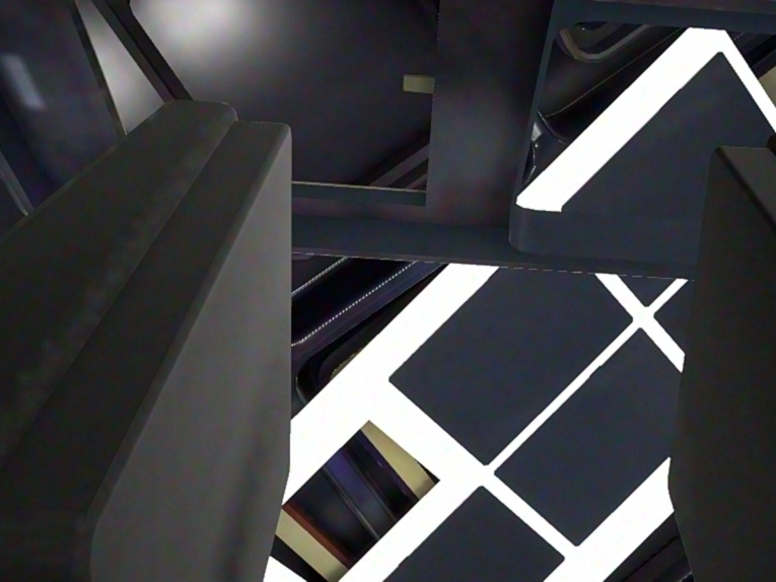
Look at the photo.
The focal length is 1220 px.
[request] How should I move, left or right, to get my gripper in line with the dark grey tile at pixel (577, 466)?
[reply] right
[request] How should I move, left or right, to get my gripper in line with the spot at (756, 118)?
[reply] right
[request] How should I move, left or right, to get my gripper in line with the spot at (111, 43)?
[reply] left
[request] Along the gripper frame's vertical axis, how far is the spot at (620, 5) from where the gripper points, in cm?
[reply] up 1.4
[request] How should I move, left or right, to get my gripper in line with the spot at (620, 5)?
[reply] right
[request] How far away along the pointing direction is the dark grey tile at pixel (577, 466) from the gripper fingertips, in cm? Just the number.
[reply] 14.9
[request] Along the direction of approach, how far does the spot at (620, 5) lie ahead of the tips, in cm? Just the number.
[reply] 2.6
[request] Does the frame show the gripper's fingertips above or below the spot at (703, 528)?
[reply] above
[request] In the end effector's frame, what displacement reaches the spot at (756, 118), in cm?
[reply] right 5.4, down 2.8 and forward 15.9
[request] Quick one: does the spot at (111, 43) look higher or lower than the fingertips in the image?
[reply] higher
